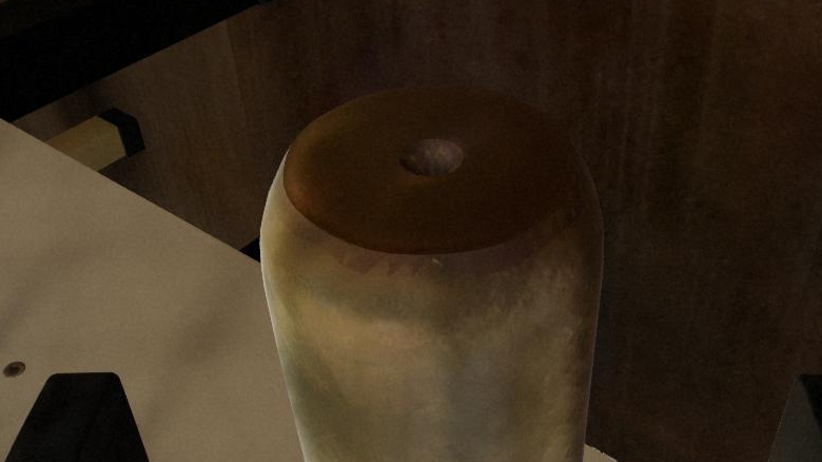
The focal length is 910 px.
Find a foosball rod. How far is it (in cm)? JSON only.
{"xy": [385, 245], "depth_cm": 7.9}
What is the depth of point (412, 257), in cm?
7.8
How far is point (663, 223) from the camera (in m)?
1.175
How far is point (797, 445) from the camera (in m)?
0.099
